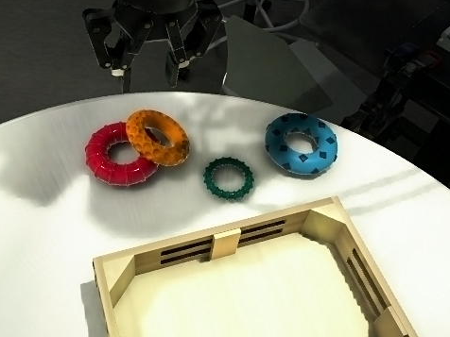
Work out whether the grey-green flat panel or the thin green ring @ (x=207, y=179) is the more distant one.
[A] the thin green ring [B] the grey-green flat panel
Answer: [B]
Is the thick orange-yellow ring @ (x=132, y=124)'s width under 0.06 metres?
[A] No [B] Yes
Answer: [A]
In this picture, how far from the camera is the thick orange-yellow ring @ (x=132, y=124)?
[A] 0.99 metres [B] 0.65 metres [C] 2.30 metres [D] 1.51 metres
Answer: [B]
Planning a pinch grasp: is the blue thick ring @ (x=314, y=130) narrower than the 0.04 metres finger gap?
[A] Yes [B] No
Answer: [B]
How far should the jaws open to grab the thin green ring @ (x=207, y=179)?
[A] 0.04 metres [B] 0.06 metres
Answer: [B]
